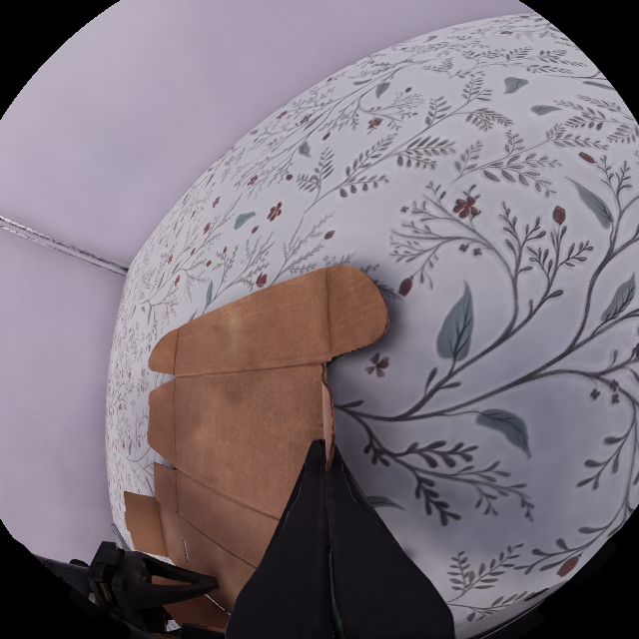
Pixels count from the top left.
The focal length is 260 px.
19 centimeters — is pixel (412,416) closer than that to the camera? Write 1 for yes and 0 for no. 1
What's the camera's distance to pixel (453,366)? Depth: 9 centimeters.
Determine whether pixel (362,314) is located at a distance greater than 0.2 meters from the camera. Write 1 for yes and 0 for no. 0
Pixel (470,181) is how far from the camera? Close to 10 centimeters.
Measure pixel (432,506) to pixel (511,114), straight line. About 22 centimeters, straight-line.
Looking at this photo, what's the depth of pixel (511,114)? It's 9 centimeters away.
